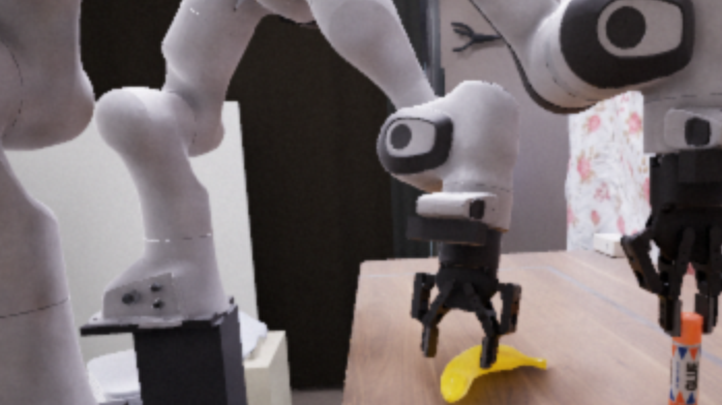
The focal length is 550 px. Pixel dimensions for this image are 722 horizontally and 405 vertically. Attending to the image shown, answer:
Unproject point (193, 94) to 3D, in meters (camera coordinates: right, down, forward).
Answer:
(-0.272, -0.179, 1.028)

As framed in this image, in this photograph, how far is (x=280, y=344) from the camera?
2.114 metres

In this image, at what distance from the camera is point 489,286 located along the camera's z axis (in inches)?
24.64

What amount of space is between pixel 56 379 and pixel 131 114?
1.577 ft

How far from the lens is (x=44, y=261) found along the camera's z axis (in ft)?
1.755

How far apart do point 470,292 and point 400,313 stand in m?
0.356

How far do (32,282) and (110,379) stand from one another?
1142mm

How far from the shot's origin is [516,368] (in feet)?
2.170

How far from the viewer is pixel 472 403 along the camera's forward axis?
57.4 centimetres

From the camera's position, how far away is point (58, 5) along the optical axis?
0.526 m

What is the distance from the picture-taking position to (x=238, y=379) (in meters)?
1.091

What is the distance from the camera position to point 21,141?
56.4cm

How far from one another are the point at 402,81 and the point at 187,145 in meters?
0.396

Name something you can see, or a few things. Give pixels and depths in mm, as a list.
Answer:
- glue stick [683, 356]: 472 mm
- banana [462, 368]: 603 mm

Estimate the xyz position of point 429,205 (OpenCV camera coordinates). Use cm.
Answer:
(7.9, 0.5, 60.8)
